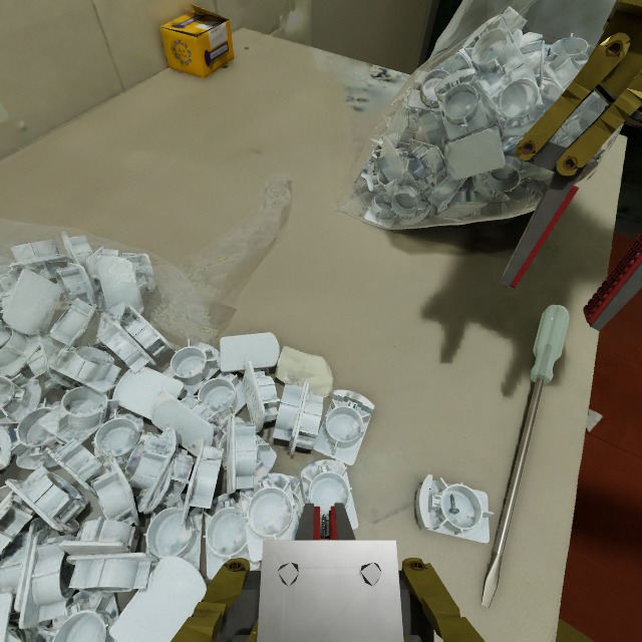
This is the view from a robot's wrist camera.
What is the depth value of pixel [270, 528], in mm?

About 214 millimeters.

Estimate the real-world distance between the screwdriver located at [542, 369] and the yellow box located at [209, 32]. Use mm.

About 572 millimeters.

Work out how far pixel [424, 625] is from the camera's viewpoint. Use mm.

About 128 millimeters.

